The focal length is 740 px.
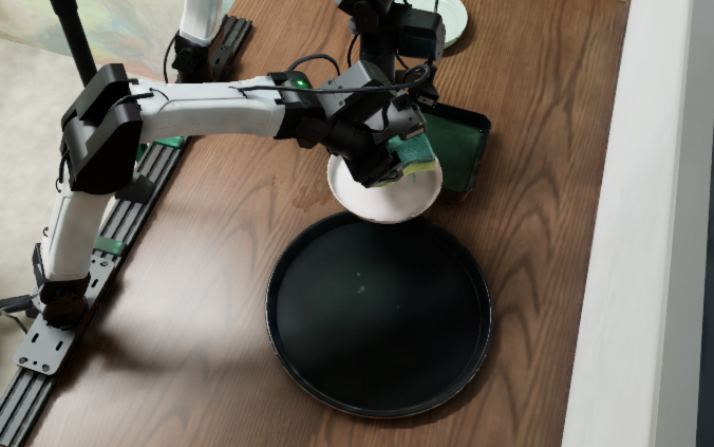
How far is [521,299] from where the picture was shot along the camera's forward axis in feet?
3.984

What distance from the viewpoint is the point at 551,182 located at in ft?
4.404

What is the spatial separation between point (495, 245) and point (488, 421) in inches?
12.02

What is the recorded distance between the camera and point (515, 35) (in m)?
1.536

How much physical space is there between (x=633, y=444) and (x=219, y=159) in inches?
33.29

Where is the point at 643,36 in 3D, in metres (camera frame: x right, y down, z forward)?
(0.521, -0.340, 1.350)

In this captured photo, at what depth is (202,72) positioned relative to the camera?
1.325 metres

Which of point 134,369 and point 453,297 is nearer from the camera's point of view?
point 134,369

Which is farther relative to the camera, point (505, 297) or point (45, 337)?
point (505, 297)

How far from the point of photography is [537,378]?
1.144 metres

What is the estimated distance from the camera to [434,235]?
4.135 feet

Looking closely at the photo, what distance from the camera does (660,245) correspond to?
887 millimetres

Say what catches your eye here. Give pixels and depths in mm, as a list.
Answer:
- round black tray (396, 343): 1159 mm

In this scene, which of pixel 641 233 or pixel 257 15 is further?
pixel 257 15

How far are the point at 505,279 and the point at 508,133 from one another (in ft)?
1.025

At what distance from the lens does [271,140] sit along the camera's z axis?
1.362 meters

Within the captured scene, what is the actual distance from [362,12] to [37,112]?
1617 millimetres

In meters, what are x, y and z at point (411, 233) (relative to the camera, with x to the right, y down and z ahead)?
(0.093, 0.016, 1.267)
